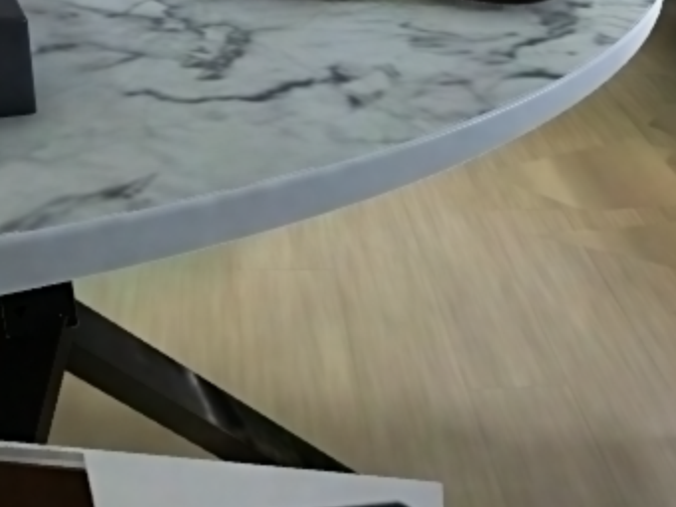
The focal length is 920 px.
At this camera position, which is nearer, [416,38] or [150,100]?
[150,100]

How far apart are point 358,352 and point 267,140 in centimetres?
104.0

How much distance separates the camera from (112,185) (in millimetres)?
262

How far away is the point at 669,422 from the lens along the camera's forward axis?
124.2cm

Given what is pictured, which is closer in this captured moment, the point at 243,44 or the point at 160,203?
the point at 160,203

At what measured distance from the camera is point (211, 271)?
144.5 centimetres

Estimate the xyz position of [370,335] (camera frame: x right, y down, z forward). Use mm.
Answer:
(50, 118, 1348)

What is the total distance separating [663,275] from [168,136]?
138.5cm

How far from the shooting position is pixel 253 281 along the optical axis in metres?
1.432

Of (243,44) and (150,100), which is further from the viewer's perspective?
(243,44)

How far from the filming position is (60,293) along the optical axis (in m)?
0.793

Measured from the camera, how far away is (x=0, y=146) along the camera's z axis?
0.904 ft

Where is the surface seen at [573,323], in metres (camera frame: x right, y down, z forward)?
(0.367, 0.108, 1.405)

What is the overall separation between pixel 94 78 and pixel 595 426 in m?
1.048

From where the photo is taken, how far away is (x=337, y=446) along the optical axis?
3.838ft

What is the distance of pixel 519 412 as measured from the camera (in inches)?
48.78

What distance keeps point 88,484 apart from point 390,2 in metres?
0.282

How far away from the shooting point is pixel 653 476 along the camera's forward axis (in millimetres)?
1161

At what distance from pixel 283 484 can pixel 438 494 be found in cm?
3.0

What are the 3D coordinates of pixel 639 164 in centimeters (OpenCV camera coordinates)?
(62.8, -18.6, 185.4)

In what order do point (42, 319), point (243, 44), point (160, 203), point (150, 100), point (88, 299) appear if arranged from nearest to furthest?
point (160, 203)
point (150, 100)
point (243, 44)
point (42, 319)
point (88, 299)

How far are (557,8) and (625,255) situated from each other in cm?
122.3

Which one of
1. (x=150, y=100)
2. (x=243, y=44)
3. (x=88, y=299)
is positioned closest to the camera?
(x=150, y=100)
